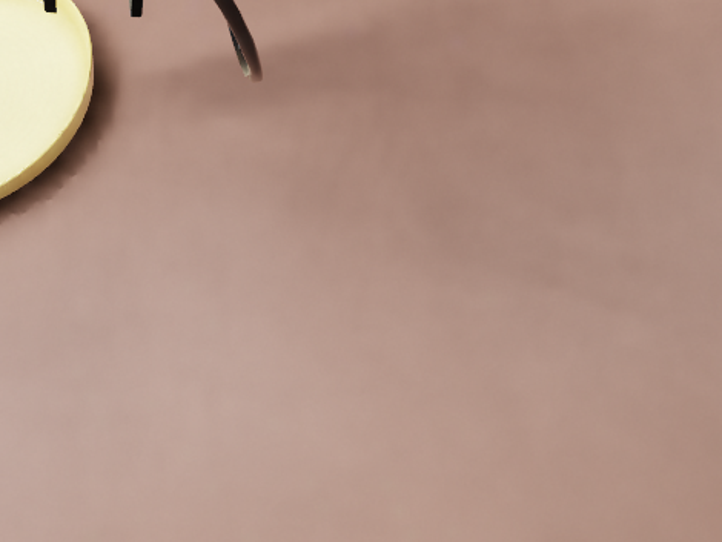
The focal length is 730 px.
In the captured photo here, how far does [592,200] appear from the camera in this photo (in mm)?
417

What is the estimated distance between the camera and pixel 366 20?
0.47 meters

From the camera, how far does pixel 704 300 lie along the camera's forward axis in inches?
15.45

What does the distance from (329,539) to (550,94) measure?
28.4 centimetres

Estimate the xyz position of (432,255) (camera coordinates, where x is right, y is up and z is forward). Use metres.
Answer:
(0.040, 0.009, 0.409)

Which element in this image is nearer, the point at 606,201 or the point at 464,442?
the point at 464,442

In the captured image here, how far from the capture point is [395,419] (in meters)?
0.38

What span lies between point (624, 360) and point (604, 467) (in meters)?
0.06

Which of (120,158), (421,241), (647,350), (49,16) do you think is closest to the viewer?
(647,350)

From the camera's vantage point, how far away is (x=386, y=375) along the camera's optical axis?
0.39 meters

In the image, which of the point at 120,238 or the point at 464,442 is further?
the point at 120,238

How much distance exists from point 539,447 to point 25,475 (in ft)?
0.85

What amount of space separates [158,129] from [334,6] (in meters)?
0.14

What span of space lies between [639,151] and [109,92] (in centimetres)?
32.6

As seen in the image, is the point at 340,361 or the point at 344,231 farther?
the point at 344,231

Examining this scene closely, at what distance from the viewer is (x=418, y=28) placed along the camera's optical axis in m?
0.47

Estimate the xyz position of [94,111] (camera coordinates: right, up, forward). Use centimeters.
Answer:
(-16.7, 10.0, 45.5)

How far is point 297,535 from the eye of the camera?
1.176 ft

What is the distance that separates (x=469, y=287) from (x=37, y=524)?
248 millimetres

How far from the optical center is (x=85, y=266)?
41.6 cm

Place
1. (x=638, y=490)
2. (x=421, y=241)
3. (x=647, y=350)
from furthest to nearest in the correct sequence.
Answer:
(x=421, y=241)
(x=647, y=350)
(x=638, y=490)

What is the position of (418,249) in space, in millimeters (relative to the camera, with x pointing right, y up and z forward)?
(32, 12, 410)

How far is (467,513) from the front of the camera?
1.177 ft
